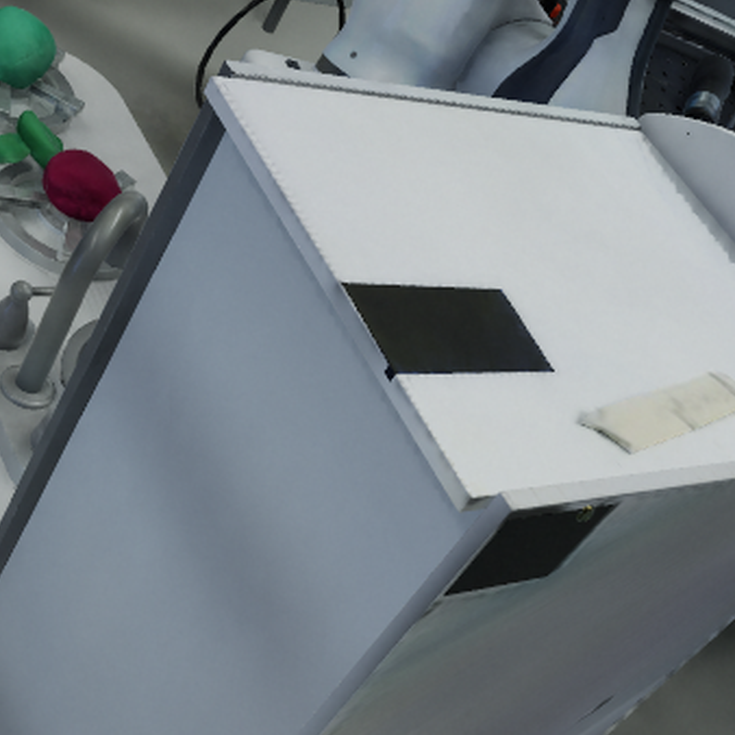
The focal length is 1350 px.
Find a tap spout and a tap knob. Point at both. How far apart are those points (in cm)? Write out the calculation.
Tap spout: pixel (105, 229), depth ≈ 85.3 cm
Tap knob: pixel (3, 331), depth ≈ 93.0 cm
Gap in the image plane ≈ 10.5 cm
Depth gap = 93.0 - 85.3 = 7.7 cm
Total distance = √(gap in the image plane² + depth gap²) = √(10.5² + 7.7²) = 13.0 cm
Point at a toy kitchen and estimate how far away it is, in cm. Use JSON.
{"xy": [703, 155], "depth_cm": 75.8}
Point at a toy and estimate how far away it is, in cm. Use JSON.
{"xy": [68, 177], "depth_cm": 104.4}
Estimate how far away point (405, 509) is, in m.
0.548
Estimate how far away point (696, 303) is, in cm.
67.4
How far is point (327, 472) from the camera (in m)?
0.586
